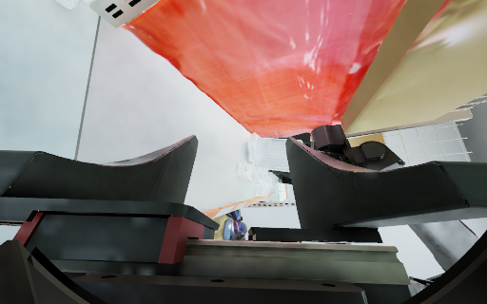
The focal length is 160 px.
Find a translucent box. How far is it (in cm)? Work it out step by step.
Location: (244, 171)
Edges: (244, 160), (244, 181)
Span in pixels = 181 - 160 = 21 px
Real span: about 7.5 cm
Depth = focal length * real span / span in pixels = 160 * 7.5 / 21 = 57.1 cm
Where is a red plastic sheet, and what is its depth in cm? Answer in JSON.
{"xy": [372, 35], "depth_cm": 21.3}
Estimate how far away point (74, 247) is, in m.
0.029
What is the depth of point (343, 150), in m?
0.391
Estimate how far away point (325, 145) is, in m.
0.377
